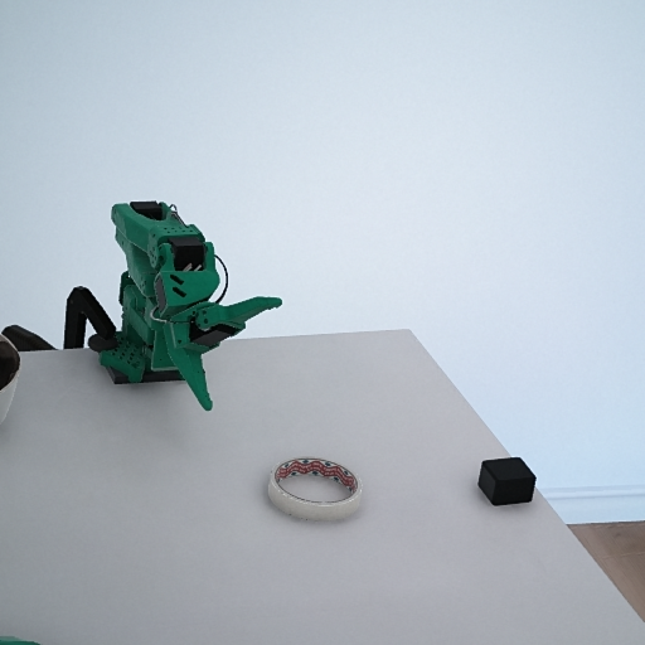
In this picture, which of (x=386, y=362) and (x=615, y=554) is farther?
(x=615, y=554)

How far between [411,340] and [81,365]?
0.389 m

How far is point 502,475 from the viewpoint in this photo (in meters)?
2.243

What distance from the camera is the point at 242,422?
2.328 m

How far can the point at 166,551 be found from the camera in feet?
6.885

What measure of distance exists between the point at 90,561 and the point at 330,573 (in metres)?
0.225

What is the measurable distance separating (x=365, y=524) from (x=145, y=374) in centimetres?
32.9

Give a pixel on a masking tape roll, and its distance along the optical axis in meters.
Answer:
[349, 476], 2.232 meters

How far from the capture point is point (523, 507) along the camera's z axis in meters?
2.253

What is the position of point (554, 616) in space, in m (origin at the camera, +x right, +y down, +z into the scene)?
(0.216, 0.274, 2.086)

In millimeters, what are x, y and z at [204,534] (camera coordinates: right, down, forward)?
(-112, 202, 2132)

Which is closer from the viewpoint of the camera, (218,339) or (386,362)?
(218,339)

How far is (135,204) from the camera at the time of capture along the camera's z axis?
2.389m

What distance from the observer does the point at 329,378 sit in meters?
2.437

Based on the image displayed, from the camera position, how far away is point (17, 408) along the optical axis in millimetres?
2293

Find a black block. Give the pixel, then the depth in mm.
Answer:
(505,474), 2246 mm

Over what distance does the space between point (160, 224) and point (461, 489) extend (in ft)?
1.367

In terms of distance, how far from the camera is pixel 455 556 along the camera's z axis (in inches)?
84.87

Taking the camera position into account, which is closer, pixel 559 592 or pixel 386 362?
pixel 559 592
